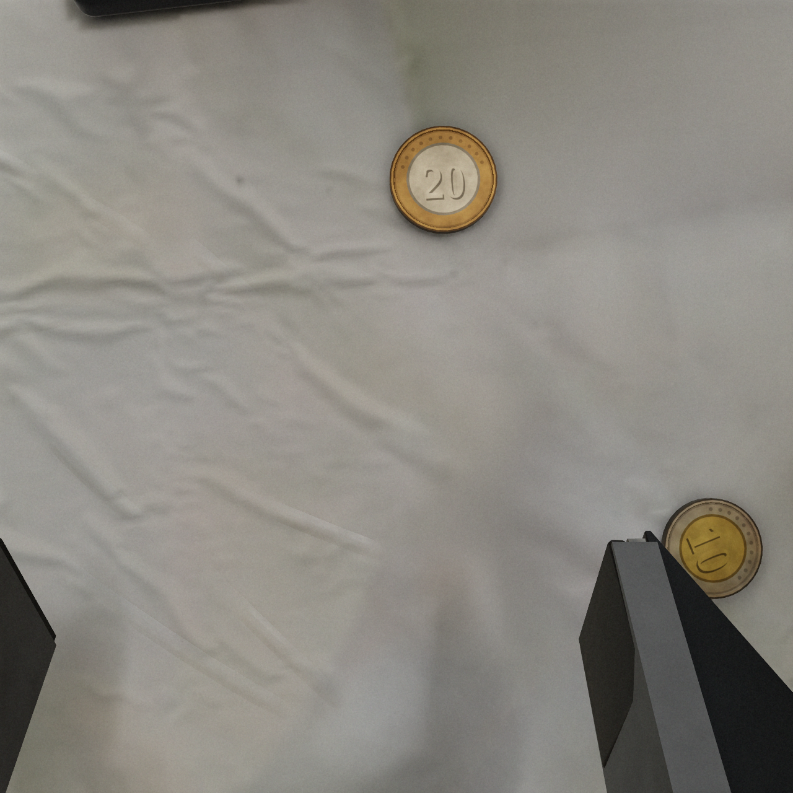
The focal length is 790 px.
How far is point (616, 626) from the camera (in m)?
0.103
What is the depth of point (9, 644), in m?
0.109
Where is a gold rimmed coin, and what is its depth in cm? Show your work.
Location: (443, 159)
Opposite edges: (389, 179), (497, 179)
Size in pixels = 497 − 389 = 108 px
Actual size ≈ 2.9 cm
Distance = focal length × actual size / size in pixels = 790 × 2.9 / 108 = 21.2 cm
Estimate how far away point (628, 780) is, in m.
0.098
